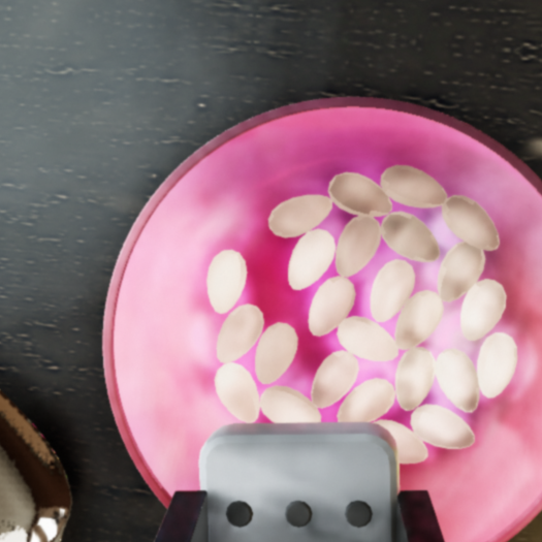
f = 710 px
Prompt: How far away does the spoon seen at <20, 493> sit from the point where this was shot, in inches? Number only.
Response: 9.0

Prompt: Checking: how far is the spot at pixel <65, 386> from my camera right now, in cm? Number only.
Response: 22.6

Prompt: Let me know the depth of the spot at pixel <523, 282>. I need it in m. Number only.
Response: 0.194

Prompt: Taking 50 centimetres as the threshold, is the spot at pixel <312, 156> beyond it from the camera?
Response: No

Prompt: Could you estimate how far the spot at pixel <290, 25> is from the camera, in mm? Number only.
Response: 209

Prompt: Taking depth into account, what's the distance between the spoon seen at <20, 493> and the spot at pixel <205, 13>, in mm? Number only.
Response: 159

